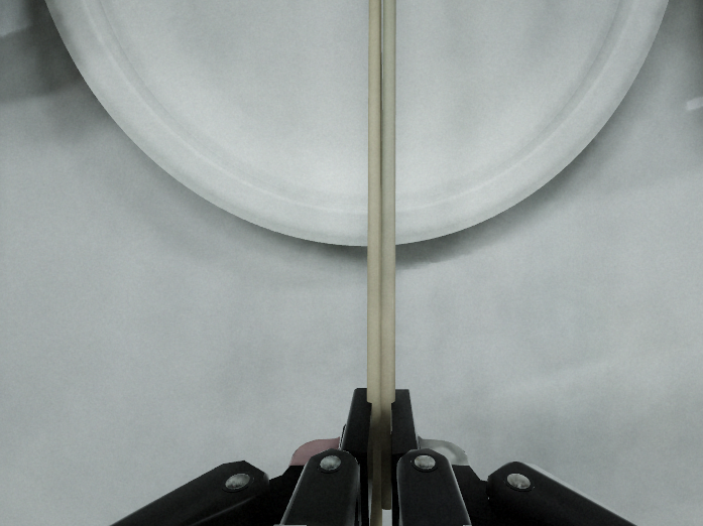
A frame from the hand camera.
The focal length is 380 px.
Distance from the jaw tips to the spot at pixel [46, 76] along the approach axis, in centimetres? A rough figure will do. 5
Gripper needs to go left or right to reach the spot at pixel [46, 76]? left
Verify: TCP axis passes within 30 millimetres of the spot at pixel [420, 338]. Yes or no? yes
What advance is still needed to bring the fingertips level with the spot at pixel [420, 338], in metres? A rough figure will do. 0.06
